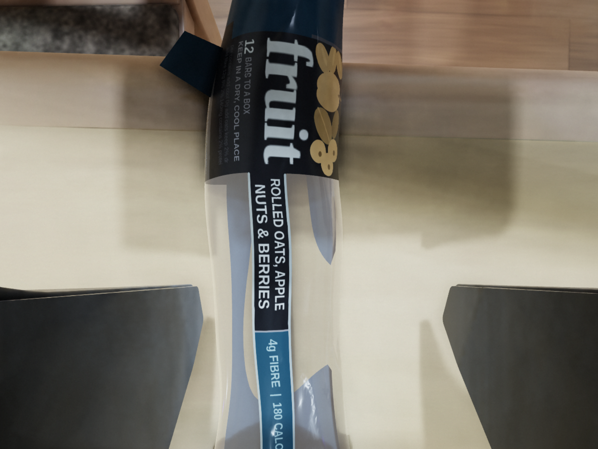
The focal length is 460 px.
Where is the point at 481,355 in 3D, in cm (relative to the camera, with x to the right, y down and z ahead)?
(3.6, 2.6, 9.1)

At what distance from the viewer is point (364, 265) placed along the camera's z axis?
13.7 centimetres

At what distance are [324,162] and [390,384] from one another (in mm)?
69

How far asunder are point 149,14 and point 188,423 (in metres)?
0.421

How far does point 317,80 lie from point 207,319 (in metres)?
0.074

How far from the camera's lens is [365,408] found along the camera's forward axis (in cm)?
13.7

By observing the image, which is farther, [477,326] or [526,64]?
[526,64]

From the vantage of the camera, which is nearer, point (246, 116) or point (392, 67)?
point (246, 116)

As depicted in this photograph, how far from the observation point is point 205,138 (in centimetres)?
12.9

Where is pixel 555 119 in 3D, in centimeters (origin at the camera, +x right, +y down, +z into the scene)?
(7.7, -3.1, 13.9)

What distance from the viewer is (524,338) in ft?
0.246

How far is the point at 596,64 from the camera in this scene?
93.0cm

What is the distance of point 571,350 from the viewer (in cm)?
6.3

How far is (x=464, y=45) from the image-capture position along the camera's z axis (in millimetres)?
918

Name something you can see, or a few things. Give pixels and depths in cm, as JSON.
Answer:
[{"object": "snack bar wrapper", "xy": [264, 89], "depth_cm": 11.8}]

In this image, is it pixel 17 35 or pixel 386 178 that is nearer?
pixel 386 178

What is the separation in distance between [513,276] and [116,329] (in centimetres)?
11.7

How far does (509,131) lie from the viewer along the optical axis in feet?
0.453
